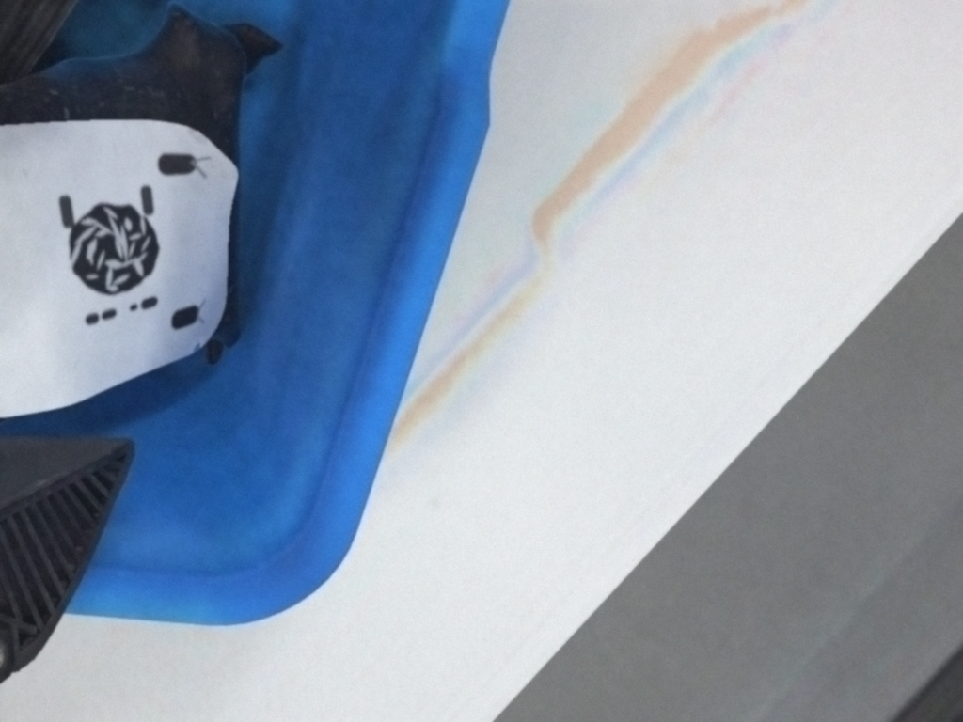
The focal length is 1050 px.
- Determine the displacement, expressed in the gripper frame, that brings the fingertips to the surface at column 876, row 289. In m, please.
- right by 0.180 m / down by 0.027 m / forward by 0.165 m
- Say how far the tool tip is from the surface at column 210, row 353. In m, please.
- about 0.086 m
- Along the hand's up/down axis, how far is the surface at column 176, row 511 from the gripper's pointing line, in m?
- down by 0.066 m
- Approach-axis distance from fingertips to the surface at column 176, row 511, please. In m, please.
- about 0.026 m
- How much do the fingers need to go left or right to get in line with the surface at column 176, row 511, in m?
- right by 0.003 m
